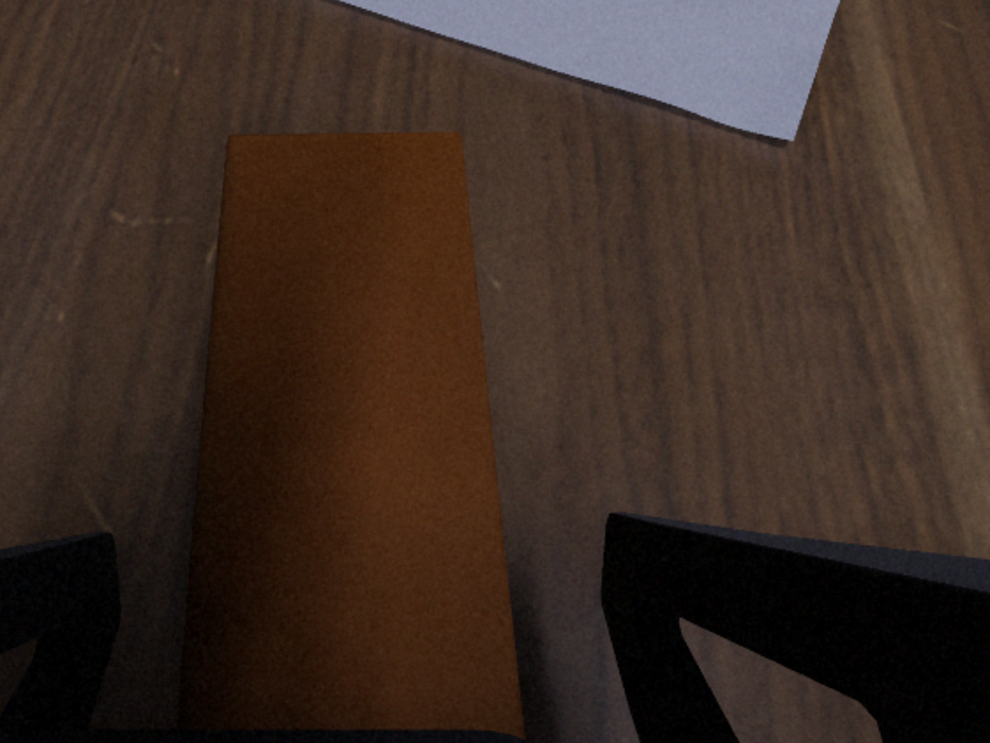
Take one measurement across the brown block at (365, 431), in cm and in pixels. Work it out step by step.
Physical span ≈ 3.8 cm
Opposite edges: (201, 427), (493, 435)
Span in pixels = √((493 - 201)² + (435 - 427)²) = 292 px
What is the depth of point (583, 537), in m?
0.155
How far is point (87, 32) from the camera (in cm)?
22.6
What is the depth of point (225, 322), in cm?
11.5
